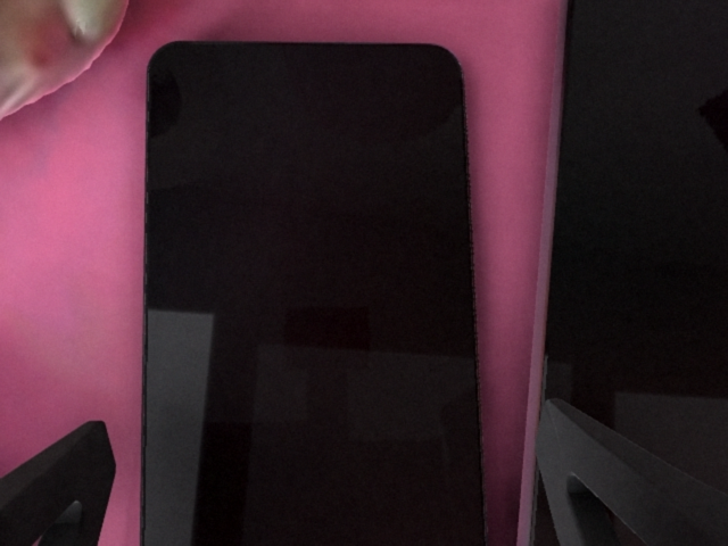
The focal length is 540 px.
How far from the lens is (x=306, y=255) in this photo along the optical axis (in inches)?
5.12

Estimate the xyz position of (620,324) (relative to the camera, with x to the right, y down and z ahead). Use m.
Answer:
(0.064, 0.013, 0.134)

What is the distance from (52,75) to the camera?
0.366 feet

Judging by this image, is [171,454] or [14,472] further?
[171,454]

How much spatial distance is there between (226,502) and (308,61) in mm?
108

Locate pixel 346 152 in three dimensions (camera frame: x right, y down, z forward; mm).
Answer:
(-4, -30, 134)

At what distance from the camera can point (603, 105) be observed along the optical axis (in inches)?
5.50

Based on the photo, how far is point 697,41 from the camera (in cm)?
14.4

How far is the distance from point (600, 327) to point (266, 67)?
0.106 m

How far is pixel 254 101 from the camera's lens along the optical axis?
0.437 ft

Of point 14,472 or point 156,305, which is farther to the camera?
point 156,305

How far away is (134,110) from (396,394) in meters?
0.099

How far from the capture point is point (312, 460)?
0.125 meters

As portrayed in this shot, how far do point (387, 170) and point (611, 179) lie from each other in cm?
5.8

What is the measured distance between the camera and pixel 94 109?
14.0 cm

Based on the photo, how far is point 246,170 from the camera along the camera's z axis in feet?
0.431
